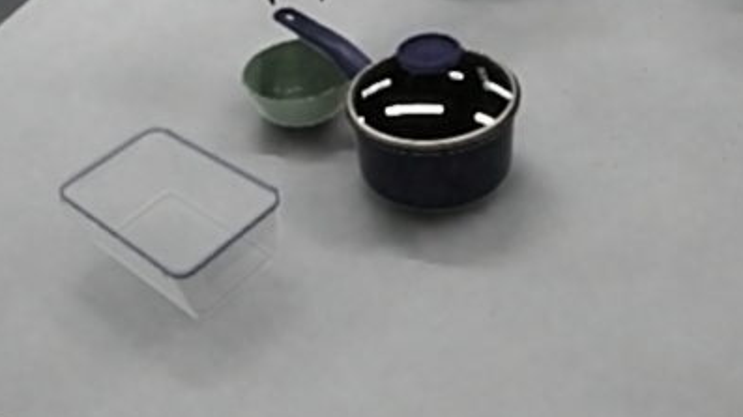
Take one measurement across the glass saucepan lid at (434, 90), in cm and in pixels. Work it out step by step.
True size ≈ 11.1 cm
Endpoints: (407, 145), (458, 43)
Size in the image = √((458 - 407)² + (145 - 43)²) = 114 px
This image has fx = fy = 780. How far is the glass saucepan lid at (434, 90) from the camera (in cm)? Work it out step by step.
Distance = focal length × true size / size in the image = 780 × 11.1 / 114 = 75.9 cm
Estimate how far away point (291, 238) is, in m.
0.774
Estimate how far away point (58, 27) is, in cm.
119.2
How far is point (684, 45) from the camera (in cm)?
93.8
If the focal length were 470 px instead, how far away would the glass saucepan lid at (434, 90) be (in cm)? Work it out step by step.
Distance = focal length × true size / size in the image = 470 × 11.1 / 114 = 45.8 cm
